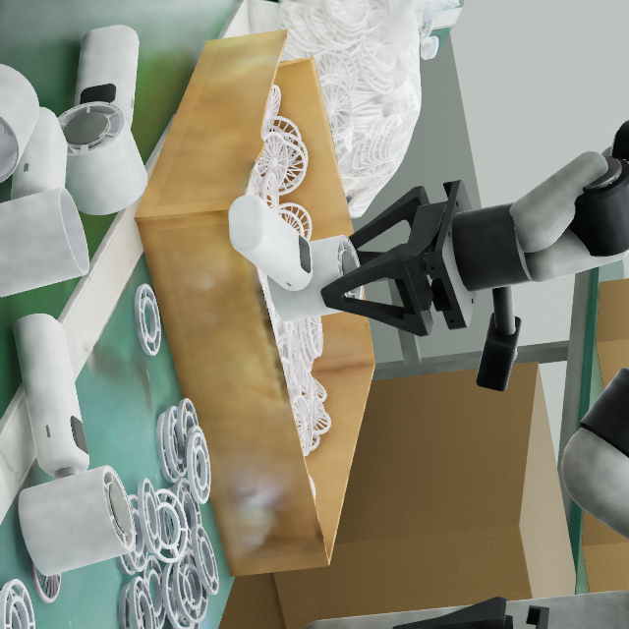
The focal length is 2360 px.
Q1. What's farther from the viewpoint: the point at column 125, row 95 or the point at column 211, row 12? Reply in plain English.
A1. Looking at the point at column 125, row 95 and the point at column 211, row 12, the one further back is the point at column 211, row 12.

Q2. Quick one: the point at column 267, row 360 or the point at column 348, row 556, which is farther out from the camera? Reply in plain English.
A2. As for the point at column 348, row 556 and the point at column 267, row 360, the farther away is the point at column 348, row 556.

Q3. Depth to the white fan near column 265, row 247, please. Reply in plain English.
A3. Looking through the camera, the white fan near column 265, row 247 is about 5.2 feet away.

Q4. Estimate the depth separation of the point at column 479, row 507 relative to the single white ring near column 150, row 308. Reply in plain English.
A4. The depth gap between the single white ring near column 150, row 308 and the farther point at column 479, row 507 is 5.9 feet.

